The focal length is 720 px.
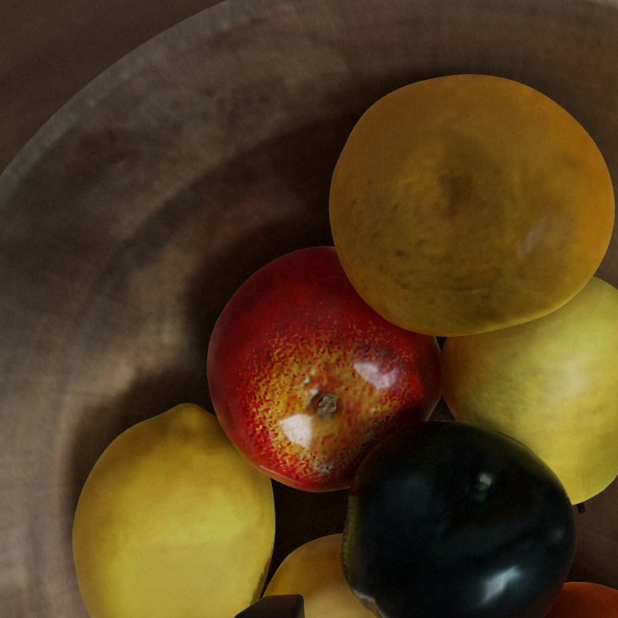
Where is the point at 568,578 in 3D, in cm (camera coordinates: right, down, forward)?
(9.5, 9.9, 25.8)

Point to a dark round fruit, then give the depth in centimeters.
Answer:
(484, 522), 17.9 centimeters

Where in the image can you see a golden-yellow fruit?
[436, 179]

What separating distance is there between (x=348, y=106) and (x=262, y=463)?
0.12 metres

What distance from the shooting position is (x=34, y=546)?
258 mm

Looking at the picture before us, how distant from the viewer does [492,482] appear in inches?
7.49

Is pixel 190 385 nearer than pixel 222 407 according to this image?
No

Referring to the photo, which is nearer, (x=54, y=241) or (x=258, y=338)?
(x=258, y=338)

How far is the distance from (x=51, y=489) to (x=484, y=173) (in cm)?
19.1

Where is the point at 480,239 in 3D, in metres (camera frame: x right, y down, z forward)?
(0.041, -0.017, 0.172)

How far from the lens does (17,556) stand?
254 millimetres

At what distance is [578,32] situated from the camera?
0.590 ft

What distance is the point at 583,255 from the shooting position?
176 millimetres

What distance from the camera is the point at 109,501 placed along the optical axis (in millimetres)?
225

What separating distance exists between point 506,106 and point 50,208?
140 millimetres

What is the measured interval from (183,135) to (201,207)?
0.098 feet

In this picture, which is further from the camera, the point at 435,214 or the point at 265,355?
the point at 265,355

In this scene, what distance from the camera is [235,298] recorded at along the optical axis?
23.6cm

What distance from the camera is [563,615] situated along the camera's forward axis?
7.92 inches
